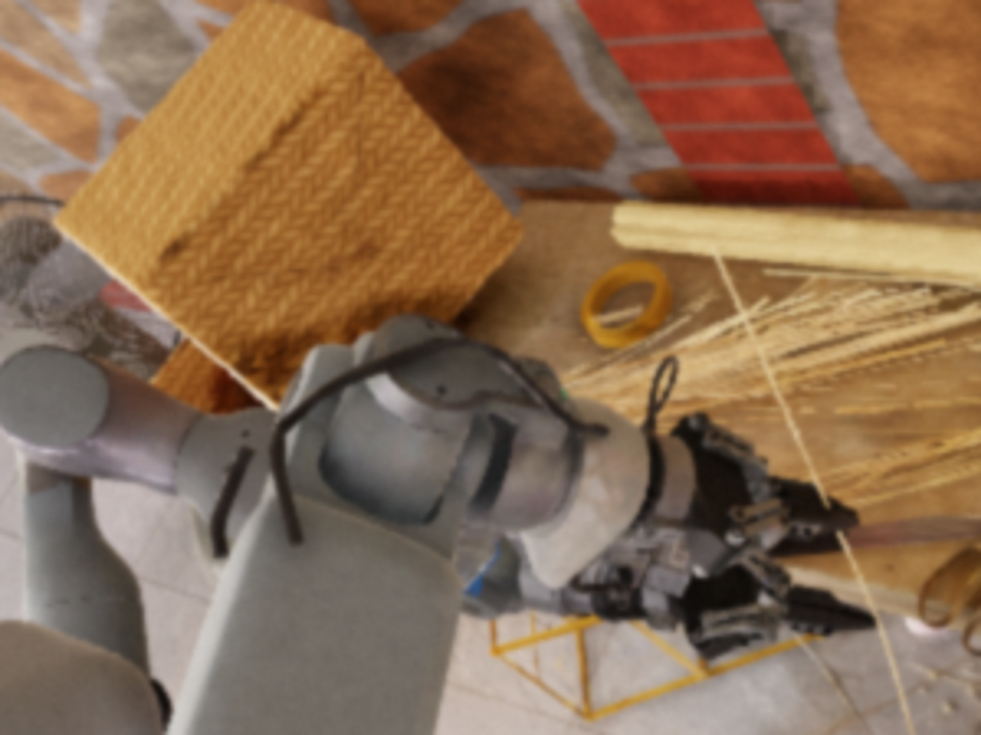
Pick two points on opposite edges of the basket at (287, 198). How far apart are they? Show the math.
True span ≈ 32.8 cm
Opposite edges: (189, 337), (409, 95)
Span in the image = sqrt((409 - 189)^2 + (337 - 95)^2) = 327 px
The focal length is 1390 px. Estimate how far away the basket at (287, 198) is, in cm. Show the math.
Distance from the camera = focal length * true span / span in the image = 1390 * 32.8 / 327 = 139.4 cm
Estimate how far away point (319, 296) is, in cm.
143.5
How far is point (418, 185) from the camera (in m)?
1.450
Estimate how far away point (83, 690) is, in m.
0.683
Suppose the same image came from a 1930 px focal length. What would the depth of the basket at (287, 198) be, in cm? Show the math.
Distance from the camera = focal length * true span / span in the image = 1930 * 32.8 / 327 = 193.6 cm
